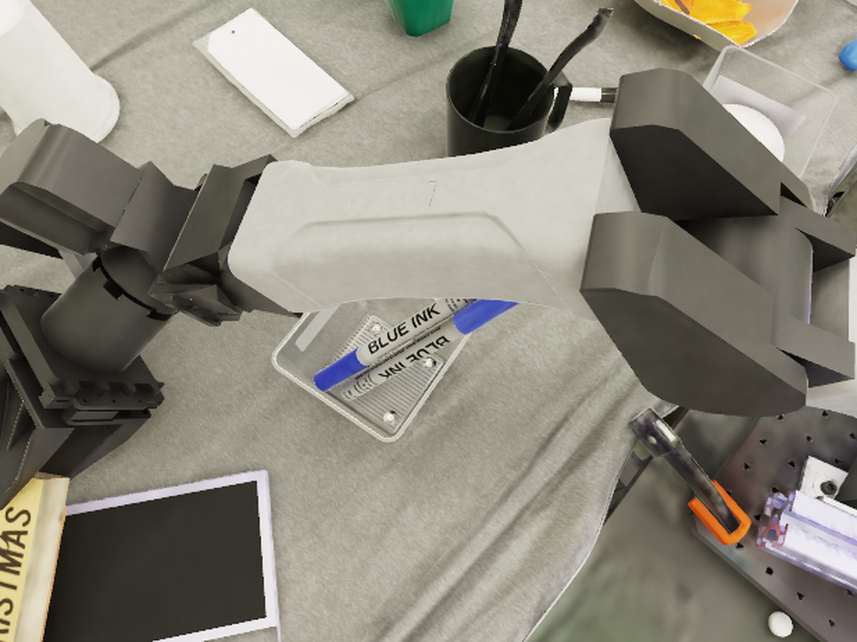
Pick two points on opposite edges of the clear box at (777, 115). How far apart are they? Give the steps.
Actual size ≈ 10.2 cm
Edge pixels: (705, 79), (820, 137)
Size in pixels = sqrt((820 - 705)^2 + (137 - 79)^2) = 129 px
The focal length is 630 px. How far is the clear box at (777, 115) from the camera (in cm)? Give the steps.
Distance = focal length * actual size / size in pixels = 630 * 10.2 / 129 = 49.8 cm
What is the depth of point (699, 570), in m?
0.462
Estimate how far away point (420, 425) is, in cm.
48.2
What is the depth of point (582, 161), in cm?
22.5
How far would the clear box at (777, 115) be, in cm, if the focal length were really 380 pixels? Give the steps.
Distance = focal length * actual size / size in pixels = 380 * 10.2 / 129 = 30.0 cm
